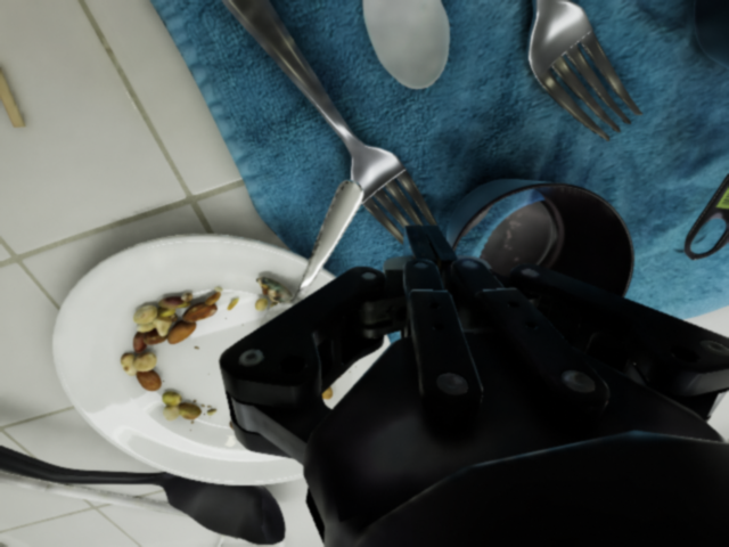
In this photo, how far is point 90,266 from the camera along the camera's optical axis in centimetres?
22.4

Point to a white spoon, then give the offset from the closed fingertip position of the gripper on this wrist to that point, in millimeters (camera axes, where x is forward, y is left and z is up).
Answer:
[399,42], offset (0, 9, 93)

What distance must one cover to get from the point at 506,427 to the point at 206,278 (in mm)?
193

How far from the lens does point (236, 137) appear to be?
0.615 ft

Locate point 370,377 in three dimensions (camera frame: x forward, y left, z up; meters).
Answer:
(0.085, -0.001, -0.023)

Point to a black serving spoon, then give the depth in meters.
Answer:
(245, 508), 0.325 meters

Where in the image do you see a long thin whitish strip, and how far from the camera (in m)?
[122,500], 0.324 m

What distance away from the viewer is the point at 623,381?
0.085 m

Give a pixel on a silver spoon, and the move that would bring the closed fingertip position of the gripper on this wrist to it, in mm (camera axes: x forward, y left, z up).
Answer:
(343, 197), offset (8, 35, 24)

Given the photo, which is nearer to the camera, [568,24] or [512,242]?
[568,24]

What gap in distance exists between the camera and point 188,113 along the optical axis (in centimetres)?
18.7

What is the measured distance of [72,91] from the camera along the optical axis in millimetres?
180

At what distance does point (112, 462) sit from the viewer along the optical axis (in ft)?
1.008

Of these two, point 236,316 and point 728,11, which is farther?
point 236,316

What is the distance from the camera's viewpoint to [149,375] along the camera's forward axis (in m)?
0.252

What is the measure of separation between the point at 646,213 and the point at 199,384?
0.305 m

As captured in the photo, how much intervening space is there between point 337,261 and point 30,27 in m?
0.177

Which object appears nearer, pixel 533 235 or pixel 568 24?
pixel 568 24

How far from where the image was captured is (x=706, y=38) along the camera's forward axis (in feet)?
0.549

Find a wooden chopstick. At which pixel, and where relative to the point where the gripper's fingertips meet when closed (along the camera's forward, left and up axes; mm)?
(10,106), offset (7, 192, 66)

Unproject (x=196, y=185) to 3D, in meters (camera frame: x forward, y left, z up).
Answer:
(0.204, 0.091, 0.048)

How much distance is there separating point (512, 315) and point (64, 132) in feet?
0.734

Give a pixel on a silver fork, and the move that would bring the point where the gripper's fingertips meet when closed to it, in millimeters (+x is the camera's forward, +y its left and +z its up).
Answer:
[259,13], offset (-17, 68, 95)
